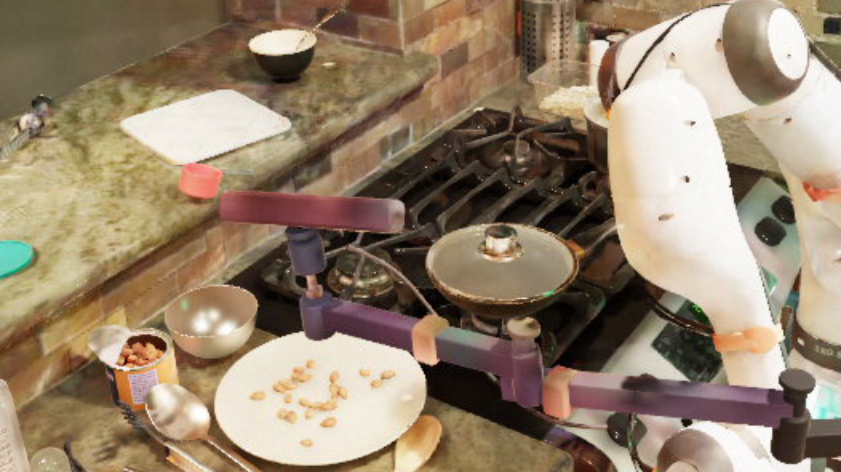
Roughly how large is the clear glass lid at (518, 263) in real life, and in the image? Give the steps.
Physical span ≈ 19.2 cm
Opposite edges: (427, 263), (573, 263)
Span in the image = 573 − 427 = 146 px
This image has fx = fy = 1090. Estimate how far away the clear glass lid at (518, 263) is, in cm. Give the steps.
Distance = focal length × physical span / span in the image = 1090 × 19.2 / 146 = 143.3 cm
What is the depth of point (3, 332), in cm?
125.4
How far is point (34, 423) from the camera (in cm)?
134.2
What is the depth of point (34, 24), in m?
2.57
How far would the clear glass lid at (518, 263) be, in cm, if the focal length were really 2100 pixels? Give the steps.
Distance = focal length × physical span / span in the image = 2100 × 19.2 / 146 = 276.2 cm
